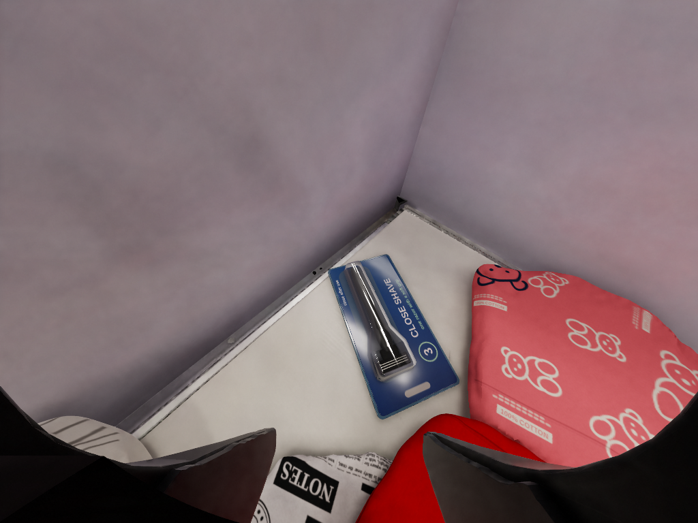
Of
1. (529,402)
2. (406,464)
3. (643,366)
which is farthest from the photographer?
(643,366)

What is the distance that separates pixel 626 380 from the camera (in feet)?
0.71

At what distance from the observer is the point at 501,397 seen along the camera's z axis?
20.2cm

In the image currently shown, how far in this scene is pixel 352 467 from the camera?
0.623 ft

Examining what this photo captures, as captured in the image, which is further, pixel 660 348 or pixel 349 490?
pixel 660 348

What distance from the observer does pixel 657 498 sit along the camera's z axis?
0.03 meters

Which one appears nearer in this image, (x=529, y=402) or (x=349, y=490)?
(x=349, y=490)

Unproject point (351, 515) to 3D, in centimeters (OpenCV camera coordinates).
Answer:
(0.2, 21.1, 17.1)

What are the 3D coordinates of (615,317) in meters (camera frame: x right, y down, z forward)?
(0.330, 0.069, 0.256)

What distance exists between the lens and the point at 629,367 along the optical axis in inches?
8.78

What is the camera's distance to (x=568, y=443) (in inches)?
7.31

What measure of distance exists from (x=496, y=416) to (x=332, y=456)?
0.16m

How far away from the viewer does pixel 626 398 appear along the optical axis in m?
0.21

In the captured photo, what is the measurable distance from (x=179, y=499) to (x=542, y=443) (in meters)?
0.28

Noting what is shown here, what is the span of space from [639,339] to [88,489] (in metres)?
0.43

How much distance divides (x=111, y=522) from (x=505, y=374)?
11.28 inches

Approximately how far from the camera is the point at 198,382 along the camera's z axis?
24.7cm
